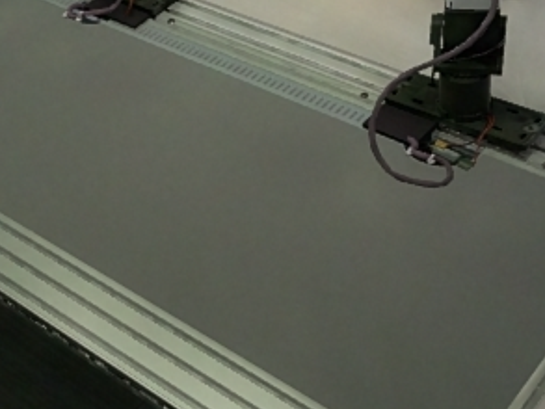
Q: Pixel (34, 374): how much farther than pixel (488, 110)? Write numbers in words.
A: Seventy-five centimetres
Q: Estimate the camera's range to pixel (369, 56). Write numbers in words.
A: One hundred forty-three centimetres
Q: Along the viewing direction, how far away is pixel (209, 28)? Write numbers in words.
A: One hundred fifty-two centimetres
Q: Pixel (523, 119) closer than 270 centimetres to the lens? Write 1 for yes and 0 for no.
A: 1
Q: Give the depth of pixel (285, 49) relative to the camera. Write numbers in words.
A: One hundred forty-seven centimetres
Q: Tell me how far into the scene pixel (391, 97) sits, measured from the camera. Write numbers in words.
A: One hundred thirty-four centimetres
